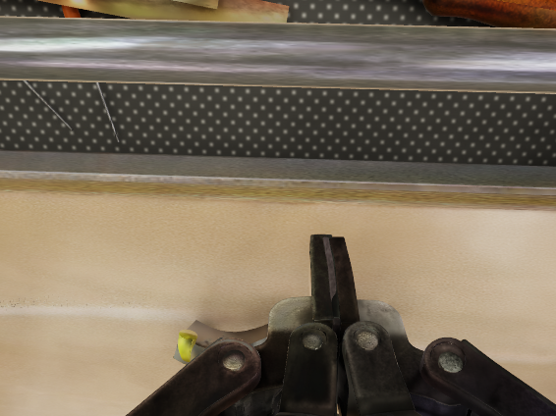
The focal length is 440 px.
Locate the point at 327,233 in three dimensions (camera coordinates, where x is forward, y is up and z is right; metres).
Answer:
(0.181, -0.010, 0.020)

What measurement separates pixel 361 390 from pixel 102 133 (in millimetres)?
258

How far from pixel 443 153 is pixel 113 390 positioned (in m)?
0.236

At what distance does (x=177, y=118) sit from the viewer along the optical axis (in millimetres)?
291

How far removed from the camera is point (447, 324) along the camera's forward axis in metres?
0.193

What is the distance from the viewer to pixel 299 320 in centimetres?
11.7

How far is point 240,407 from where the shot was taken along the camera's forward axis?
0.333 feet

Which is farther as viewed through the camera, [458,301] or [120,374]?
[120,374]

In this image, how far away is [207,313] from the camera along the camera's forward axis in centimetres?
19.8

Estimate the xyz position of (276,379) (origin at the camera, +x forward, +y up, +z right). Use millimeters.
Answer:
(103, -40, 0)

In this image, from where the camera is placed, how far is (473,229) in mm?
176

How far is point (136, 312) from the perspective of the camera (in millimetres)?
200

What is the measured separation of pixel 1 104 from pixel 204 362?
275 millimetres

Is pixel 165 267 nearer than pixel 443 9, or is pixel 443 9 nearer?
pixel 165 267

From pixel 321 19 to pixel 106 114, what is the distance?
150 mm

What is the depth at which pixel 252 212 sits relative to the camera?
0.589ft

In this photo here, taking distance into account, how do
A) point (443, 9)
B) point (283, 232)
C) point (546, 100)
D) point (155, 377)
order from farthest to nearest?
point (546, 100) > point (443, 9) > point (155, 377) > point (283, 232)

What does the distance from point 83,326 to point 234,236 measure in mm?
84

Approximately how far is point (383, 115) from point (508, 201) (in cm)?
12.1

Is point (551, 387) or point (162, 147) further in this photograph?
point (162, 147)

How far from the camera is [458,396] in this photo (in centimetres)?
9.6

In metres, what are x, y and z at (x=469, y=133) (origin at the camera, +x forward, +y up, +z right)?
(0.283, 0.048, 0.124)

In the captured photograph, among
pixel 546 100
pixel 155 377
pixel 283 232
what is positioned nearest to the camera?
pixel 283 232
